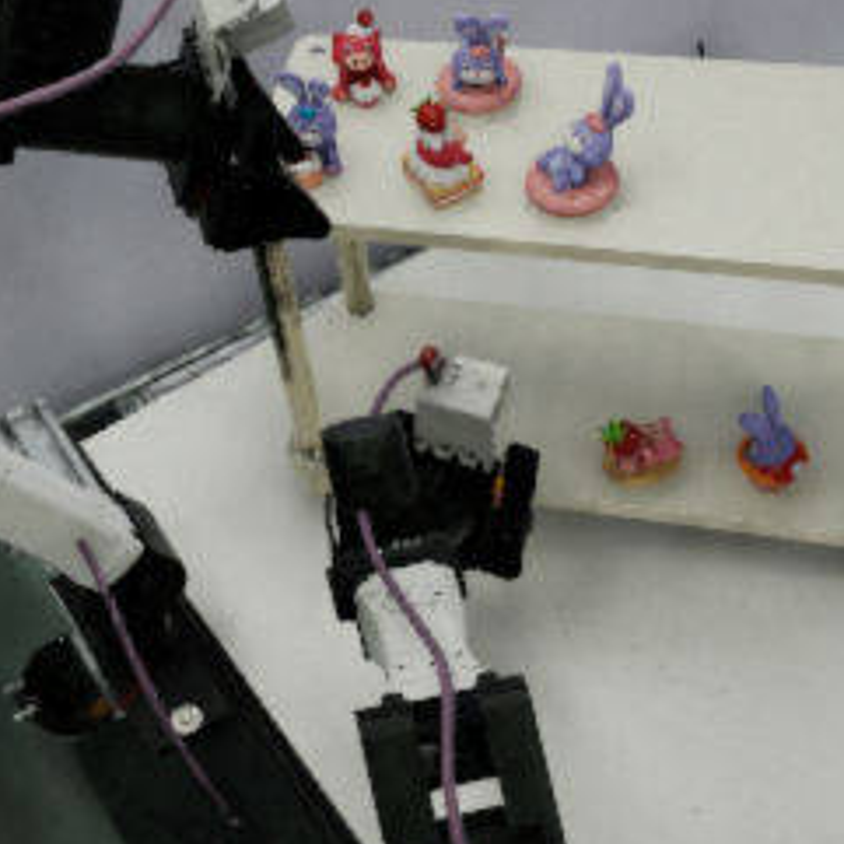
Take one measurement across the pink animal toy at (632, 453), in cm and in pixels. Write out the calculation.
True size ≈ 6.5 cm
Edge pixels: (602, 455), (682, 450)
Size in pixels = √((682 − 602)² + (455 − 450)²) = 80 px
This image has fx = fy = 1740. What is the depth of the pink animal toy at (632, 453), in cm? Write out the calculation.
Distance = focal length × true size / size in pixels = 1740 × 6.5 / 80 = 141.4 cm
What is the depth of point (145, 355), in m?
1.65
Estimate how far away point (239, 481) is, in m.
1.53
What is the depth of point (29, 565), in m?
1.50
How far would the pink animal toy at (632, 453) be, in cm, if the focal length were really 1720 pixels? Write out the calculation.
Distance = focal length × true size / size in pixels = 1720 × 6.5 / 80 = 139.8 cm
